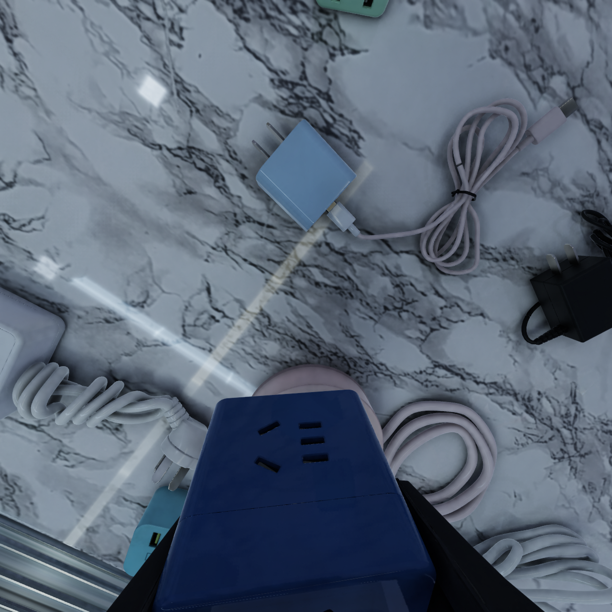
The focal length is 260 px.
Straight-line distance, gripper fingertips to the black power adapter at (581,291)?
21.9 centimeters
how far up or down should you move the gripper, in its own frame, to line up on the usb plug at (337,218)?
Up 9.3 centimeters
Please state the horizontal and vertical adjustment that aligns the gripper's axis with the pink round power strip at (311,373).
Right 1.8 centimeters and down 1.1 centimeters
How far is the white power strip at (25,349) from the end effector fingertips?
18.3 centimeters
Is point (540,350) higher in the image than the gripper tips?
Yes
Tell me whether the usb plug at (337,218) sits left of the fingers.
No
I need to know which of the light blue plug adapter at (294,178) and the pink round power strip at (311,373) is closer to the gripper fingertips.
The pink round power strip
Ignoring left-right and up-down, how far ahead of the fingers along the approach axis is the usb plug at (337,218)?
10.6 centimeters
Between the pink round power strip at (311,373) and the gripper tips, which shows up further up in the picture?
The pink round power strip at (311,373)
